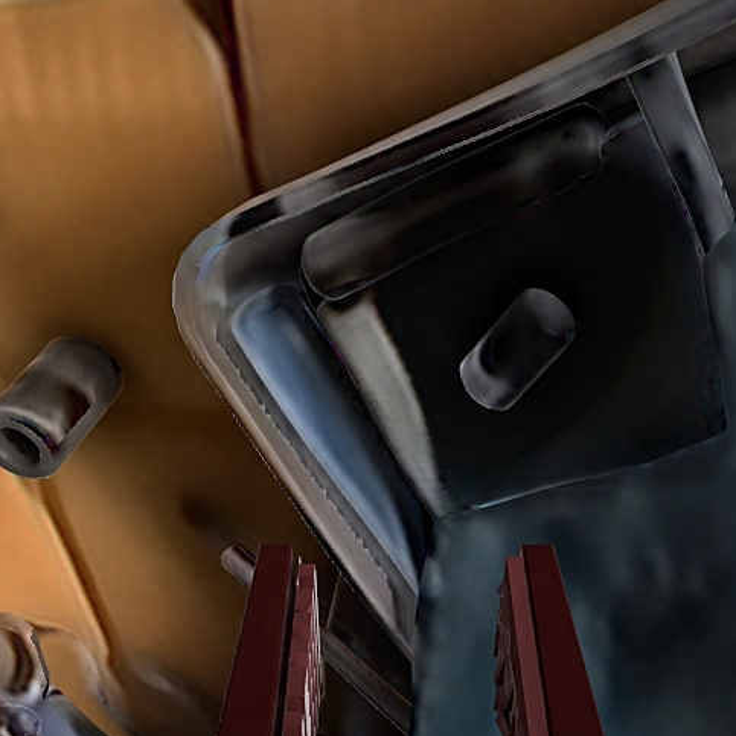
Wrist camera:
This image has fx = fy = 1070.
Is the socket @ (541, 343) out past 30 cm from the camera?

no

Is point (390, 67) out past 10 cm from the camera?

yes

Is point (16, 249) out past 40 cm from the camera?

no

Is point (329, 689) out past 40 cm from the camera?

no

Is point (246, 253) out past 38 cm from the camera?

no

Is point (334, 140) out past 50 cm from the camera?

no

